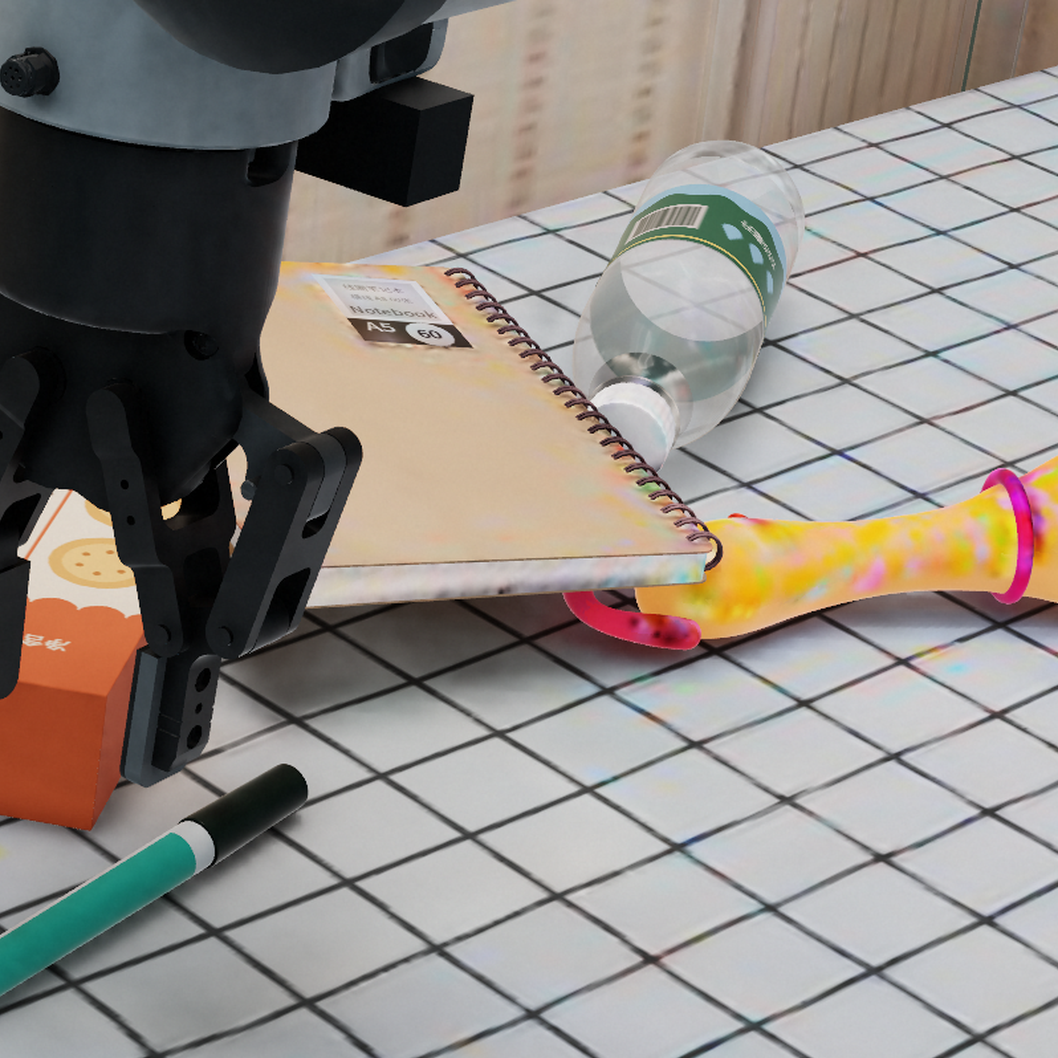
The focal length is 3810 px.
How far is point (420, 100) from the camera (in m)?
0.939
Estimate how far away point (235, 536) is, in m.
1.142
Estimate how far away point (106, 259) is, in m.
0.887
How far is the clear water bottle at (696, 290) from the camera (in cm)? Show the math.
True size ≈ 6.0 cm
Edges: (615, 249), (767, 326)
Size in pixels = √((767 - 615)² + (326 - 249)²) = 170 px
Distance = focal length · true size / size in pixels = 3810 · 6.0 / 170 = 134.5 cm
